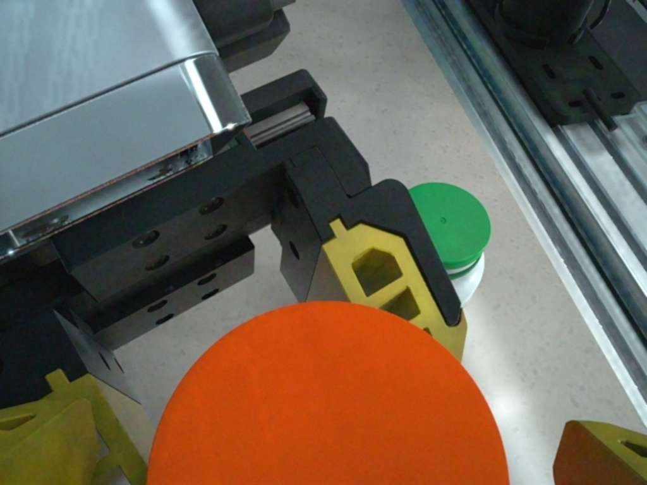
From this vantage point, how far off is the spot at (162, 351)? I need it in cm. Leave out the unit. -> 30
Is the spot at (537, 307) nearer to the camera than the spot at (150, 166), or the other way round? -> spot at (150, 166)
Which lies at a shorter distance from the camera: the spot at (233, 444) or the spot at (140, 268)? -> spot at (233, 444)
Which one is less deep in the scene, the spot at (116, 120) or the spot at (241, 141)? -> spot at (116, 120)
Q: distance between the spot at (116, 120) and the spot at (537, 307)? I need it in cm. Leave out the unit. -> 30
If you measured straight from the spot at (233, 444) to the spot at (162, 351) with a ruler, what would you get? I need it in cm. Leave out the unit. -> 23
